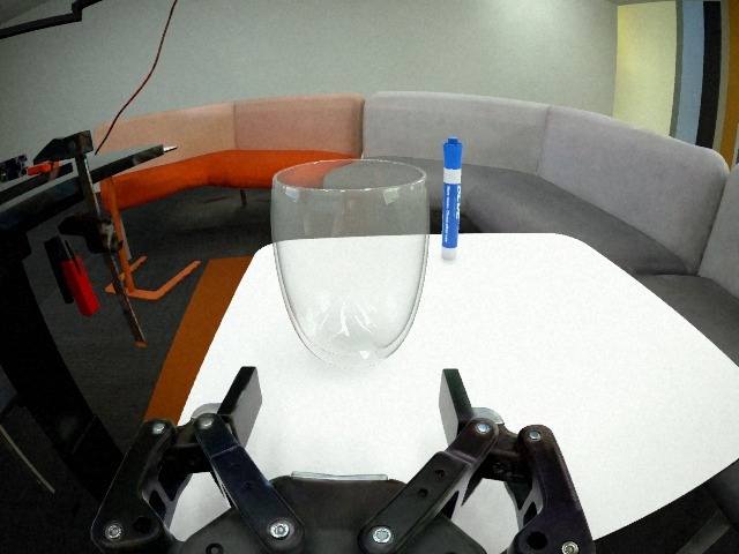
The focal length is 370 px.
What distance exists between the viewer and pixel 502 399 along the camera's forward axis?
197 mm

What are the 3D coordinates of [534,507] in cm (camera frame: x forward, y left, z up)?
(9.4, -5.3, -7.5)

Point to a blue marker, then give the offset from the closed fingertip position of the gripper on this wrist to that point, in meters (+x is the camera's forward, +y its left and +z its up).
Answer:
(450,239), offset (0.173, -0.089, 0.082)

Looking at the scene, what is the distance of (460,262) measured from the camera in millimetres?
359

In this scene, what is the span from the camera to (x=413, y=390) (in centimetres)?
20.7

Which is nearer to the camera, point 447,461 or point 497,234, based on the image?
point 447,461

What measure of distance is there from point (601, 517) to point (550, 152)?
1908 millimetres

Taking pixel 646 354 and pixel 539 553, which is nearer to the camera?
pixel 539 553

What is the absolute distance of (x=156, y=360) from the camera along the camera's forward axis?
1.116 metres

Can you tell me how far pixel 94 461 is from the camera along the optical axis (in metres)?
0.349

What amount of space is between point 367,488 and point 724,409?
0.845ft

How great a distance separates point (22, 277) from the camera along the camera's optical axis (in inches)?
10.48

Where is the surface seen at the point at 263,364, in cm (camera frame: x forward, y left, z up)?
(22.6, 6.8, -5.6)

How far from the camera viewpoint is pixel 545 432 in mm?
112

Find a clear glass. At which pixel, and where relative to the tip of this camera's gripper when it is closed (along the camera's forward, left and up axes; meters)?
[358, 249], offset (-0.013, -0.005, 0.058)

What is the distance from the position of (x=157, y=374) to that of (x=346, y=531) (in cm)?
122.8

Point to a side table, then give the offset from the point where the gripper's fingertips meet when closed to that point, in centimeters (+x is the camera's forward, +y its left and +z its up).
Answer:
[178,278], offset (145.5, 92.6, 3.7)

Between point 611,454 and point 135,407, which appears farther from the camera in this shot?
point 135,407

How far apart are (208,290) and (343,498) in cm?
163.0

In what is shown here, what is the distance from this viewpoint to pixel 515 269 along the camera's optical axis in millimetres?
346
